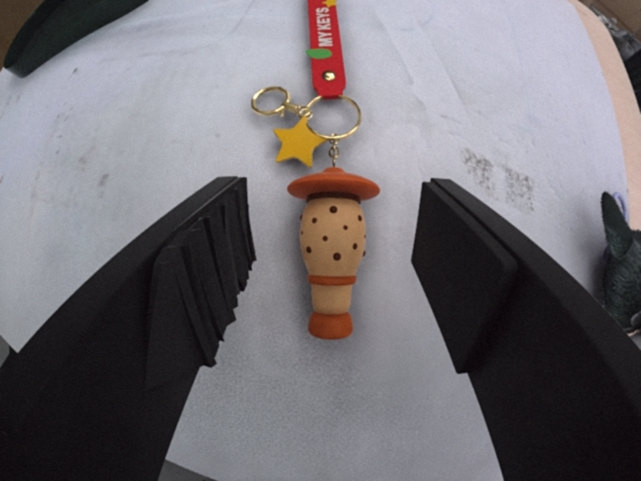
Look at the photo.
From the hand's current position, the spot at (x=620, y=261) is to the right.
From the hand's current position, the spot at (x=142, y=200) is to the left.
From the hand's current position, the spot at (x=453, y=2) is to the right.
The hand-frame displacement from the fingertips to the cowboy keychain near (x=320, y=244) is 0.5 cm to the left, 1.5 cm down and 1.4 cm forward.
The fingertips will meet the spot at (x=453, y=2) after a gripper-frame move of 9.6 cm to the right, 13.2 cm up and 14.5 cm forward.
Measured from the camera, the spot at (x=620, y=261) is 9.9 cm away.
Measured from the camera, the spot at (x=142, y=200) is 13.8 cm away.
